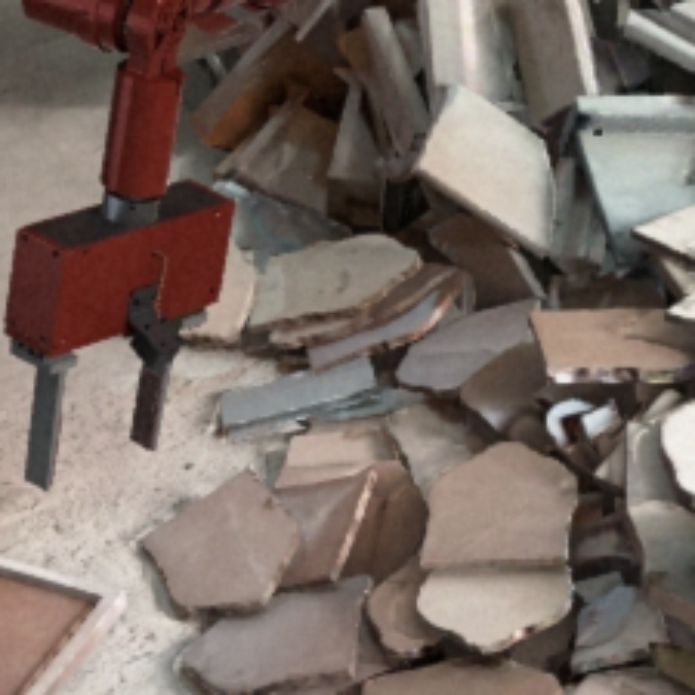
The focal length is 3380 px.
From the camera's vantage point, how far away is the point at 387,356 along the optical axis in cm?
249.5

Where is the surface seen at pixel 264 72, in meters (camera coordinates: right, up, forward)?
(-0.066, 0.218, 2.674)

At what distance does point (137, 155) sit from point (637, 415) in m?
0.392

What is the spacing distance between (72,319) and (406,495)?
0.308 meters

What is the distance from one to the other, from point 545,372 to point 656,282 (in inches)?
8.16

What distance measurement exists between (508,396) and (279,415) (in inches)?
7.63

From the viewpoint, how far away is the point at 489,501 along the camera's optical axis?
88.44 inches

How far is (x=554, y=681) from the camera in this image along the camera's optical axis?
6.917ft

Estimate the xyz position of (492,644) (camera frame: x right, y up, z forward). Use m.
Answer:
(0.091, -0.185, 2.128)

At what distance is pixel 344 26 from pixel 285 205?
0.480ft

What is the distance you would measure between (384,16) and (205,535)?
1.592 feet

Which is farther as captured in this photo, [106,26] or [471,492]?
[471,492]

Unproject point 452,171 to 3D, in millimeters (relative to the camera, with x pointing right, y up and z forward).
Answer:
(77, 128, 2464)

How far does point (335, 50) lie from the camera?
262.0 cm

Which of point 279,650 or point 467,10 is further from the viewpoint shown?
point 467,10

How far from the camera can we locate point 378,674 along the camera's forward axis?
2169 millimetres

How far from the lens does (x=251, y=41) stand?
272.4 cm

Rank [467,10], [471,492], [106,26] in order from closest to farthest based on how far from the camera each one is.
[106,26] → [471,492] → [467,10]

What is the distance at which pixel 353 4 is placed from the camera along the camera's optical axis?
102.81 inches

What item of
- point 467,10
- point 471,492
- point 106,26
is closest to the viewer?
point 106,26

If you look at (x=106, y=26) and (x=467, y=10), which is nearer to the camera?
(x=106, y=26)

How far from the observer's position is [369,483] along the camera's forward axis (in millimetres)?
2297

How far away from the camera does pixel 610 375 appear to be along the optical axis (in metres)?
2.260
